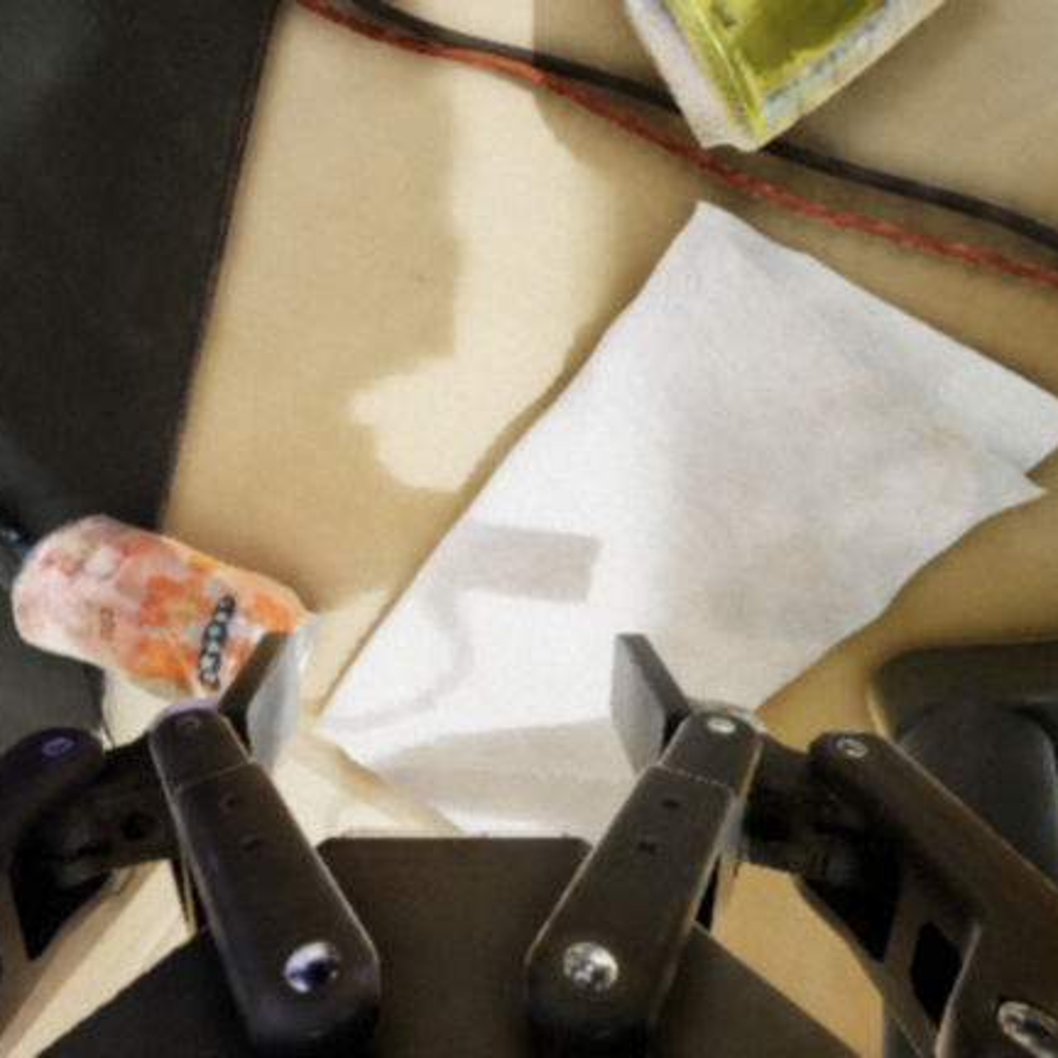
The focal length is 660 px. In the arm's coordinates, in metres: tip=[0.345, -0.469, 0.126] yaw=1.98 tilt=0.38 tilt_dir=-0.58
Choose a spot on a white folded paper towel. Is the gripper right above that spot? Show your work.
White folded paper towel: pixel (679, 473)
Where the gripper would land: (523, 523)
Offset right in the picture ≈ 0.048 m
Offset up in the picture ≈ 0.027 m
Picture right, in the arm's axes = (cos(yaw), sin(yaw)) = (cos(1.98), sin(1.98)) = (-0.398, 0.917)
Picture up, in the arm's axes = (-sin(yaw), cos(yaw)) = (-0.917, -0.398)
Move = offset right × picture right + offset up × picture up = 0.048 × (-0.398, 0.917) + 0.027 × (-0.917, -0.398) = (-0.044, 0.033) m
Target = tip + move = (0.345, -0.469) + (-0.044, 0.033) = (0.301, -0.436) m
Length of the move = √((-0.044)² + 0.033²) = 0.055 m
Lined up (within 0.02 m)? 0.055 ≥ 0.02, so no
